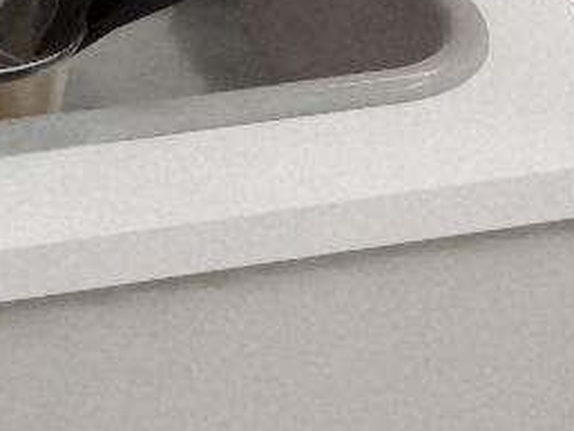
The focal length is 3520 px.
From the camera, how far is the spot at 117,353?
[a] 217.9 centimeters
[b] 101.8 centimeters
b
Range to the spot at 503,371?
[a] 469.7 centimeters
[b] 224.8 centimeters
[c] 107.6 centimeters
c
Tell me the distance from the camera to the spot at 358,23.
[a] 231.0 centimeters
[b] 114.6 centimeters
b
